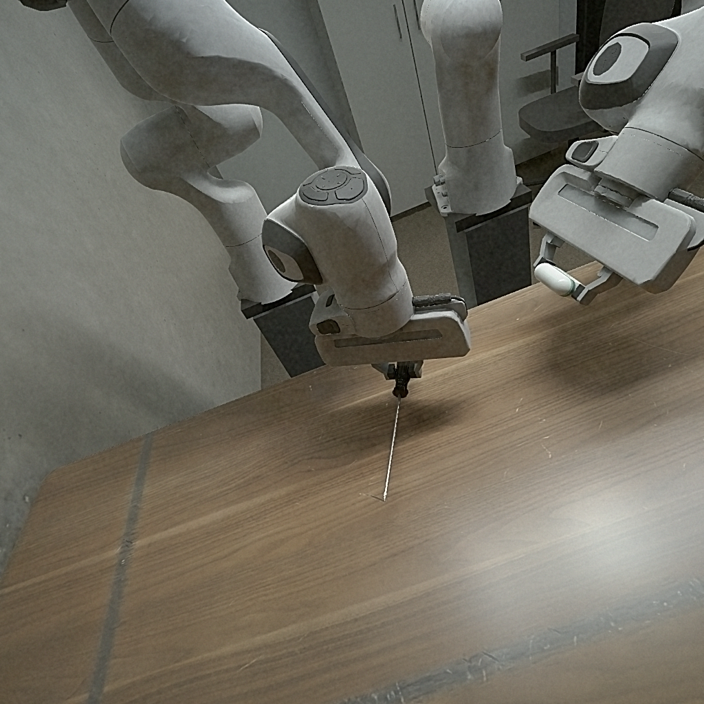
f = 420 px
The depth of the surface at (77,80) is 1476 millimeters.
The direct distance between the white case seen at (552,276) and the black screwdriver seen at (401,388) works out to 232 millimeters.
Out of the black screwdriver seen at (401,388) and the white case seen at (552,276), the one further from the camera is the black screwdriver.
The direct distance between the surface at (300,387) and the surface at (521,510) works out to 399 millimeters.
